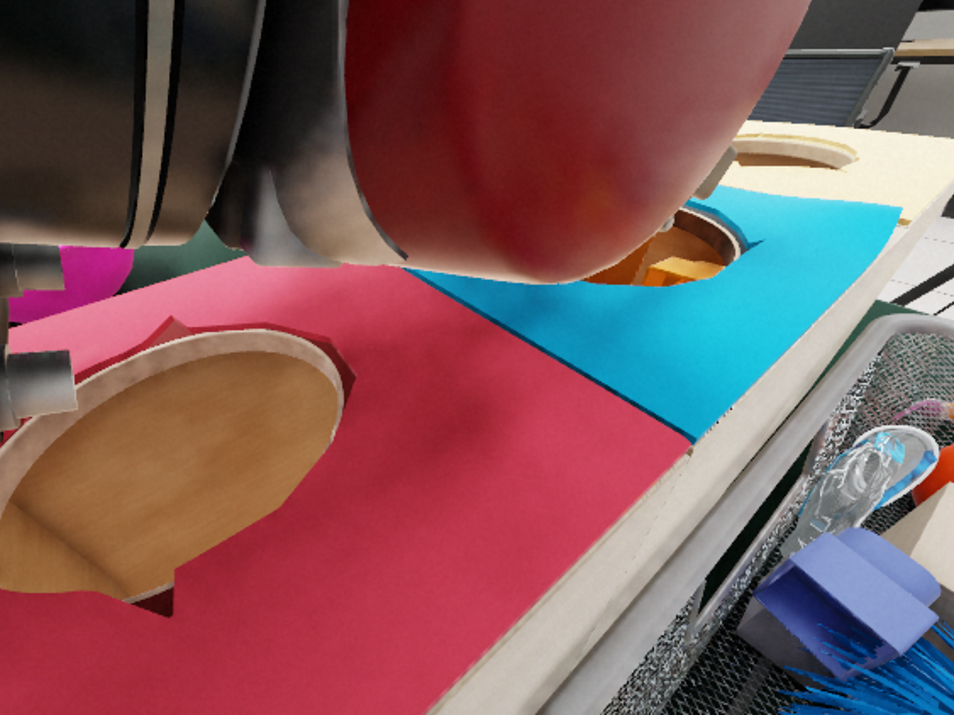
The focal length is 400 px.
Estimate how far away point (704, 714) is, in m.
0.149
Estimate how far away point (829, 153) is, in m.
0.193
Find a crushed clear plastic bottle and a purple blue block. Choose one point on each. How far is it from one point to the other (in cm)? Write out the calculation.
Crushed clear plastic bottle: pixel (831, 502), depth ≈ 15.9 cm
Purple blue block: pixel (841, 590), depth ≈ 12.3 cm
Difference across the image ≈ 3.5 cm
Depth difference = 15.9 − 12.3 = 3.6 cm
Total distance = √(difference across the image² + depth difference²) = √(3.5² + 3.6²) = 5.0 cm
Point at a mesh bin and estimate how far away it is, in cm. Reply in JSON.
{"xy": [646, 626], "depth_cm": 10.6}
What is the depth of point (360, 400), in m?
0.075
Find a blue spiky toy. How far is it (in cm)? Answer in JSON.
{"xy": [917, 693], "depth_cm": 11.4}
